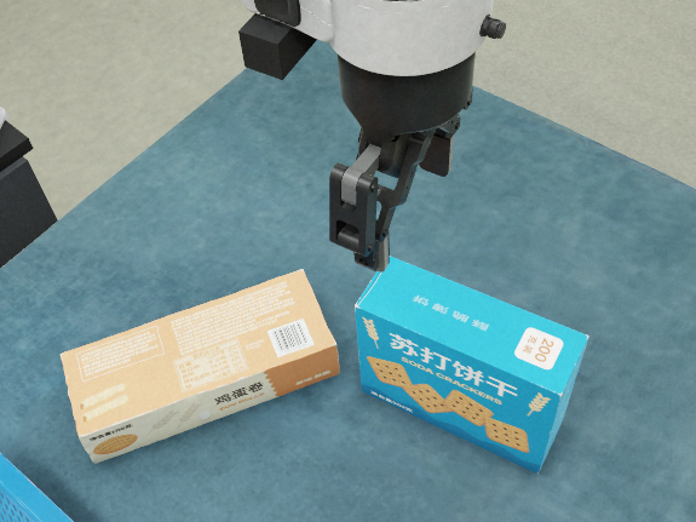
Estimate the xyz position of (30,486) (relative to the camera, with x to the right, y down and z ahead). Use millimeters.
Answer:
(-228, 162, 625)

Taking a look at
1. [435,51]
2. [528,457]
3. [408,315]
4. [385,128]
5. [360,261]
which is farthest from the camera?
[528,457]

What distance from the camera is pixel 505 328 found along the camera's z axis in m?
0.650

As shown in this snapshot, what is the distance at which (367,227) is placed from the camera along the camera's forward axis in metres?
0.501

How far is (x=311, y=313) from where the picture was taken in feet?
2.520

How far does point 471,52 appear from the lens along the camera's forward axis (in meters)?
0.446

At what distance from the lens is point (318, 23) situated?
0.445m

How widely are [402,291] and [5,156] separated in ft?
1.730

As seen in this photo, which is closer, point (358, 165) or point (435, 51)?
point (435, 51)

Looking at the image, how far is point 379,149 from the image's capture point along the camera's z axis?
0.498 metres

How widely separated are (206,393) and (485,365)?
238mm

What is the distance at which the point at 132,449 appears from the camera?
2.472 ft

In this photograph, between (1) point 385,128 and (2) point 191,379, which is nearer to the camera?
(1) point 385,128

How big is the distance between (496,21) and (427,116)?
0.062m

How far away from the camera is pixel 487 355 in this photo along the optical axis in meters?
0.637

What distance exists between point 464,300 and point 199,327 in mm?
240

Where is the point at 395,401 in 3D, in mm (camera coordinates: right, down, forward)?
(40, 120, 758)
